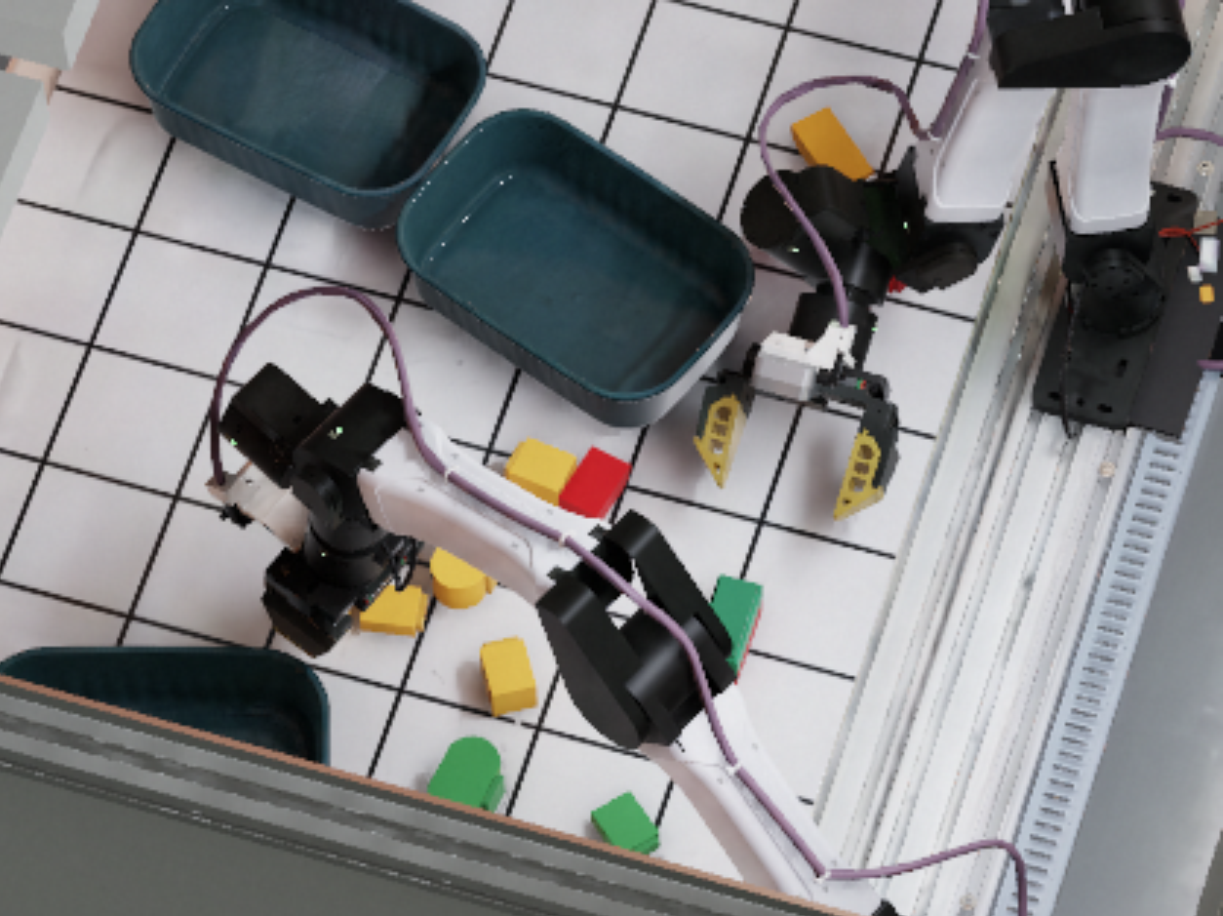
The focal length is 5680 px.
length (the teal container @ (522, 279)): 0.25 m
dist the teal container @ (522, 279) to the yellow-orange toy brick @ (513, 689): 0.34 m
the teal container @ (522, 279) physical width: 0.17 m
the yellow-orange toy brick @ (513, 689) camera range: 3.90 m
